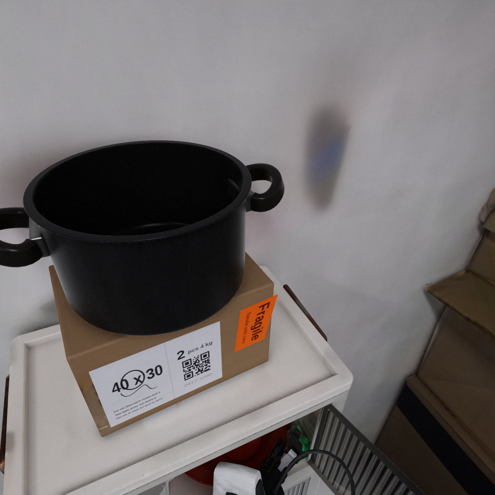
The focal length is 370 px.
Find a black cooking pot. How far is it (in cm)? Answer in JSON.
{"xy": [112, 236], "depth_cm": 32.2}
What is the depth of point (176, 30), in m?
0.478
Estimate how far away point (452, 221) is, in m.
1.001
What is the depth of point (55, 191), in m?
0.440
